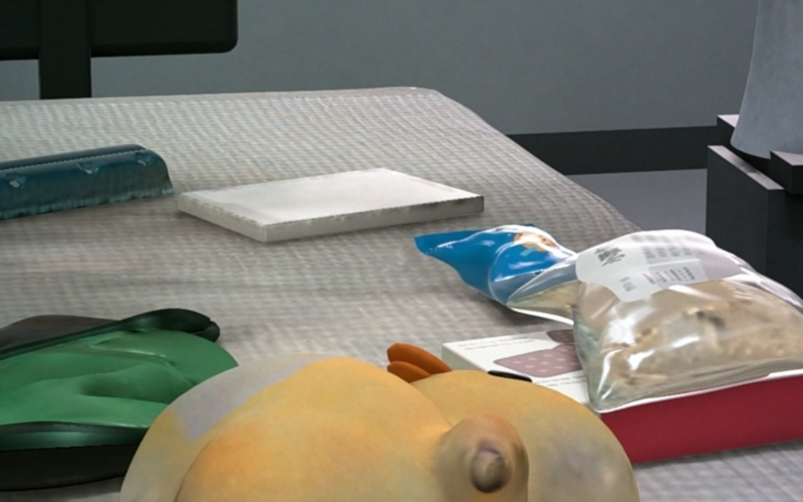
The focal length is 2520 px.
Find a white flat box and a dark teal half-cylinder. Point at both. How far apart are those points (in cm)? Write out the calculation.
White flat box: pixel (248, 218), depth ≈ 136.6 cm
Dark teal half-cylinder: pixel (52, 189), depth ≈ 142.7 cm
Difference in the image plane ≈ 11.6 cm
Depth difference = 142.7 - 136.6 = 6.1 cm
Distance = √(difference in the image plane² + depth difference²) = √(11.6² + 6.1²) = 13.1 cm
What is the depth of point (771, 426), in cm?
100.1
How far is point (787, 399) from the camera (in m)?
1.002
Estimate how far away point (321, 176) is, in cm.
148.0
